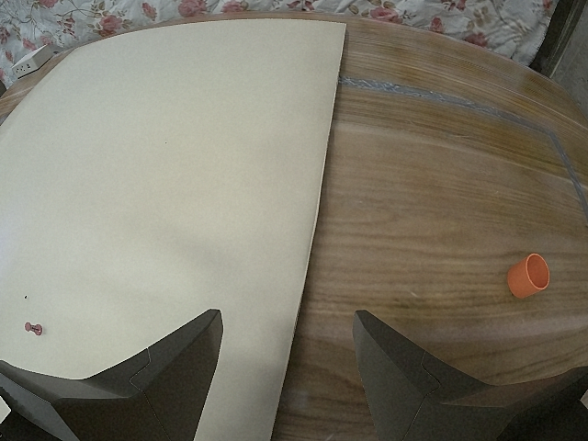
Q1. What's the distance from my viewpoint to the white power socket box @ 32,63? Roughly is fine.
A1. Approximately 40 cm.

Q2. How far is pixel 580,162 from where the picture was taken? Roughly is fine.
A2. Looks like 24 cm.

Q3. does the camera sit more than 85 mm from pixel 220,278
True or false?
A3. True.

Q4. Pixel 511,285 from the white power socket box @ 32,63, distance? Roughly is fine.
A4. My estimate is 101 cm.

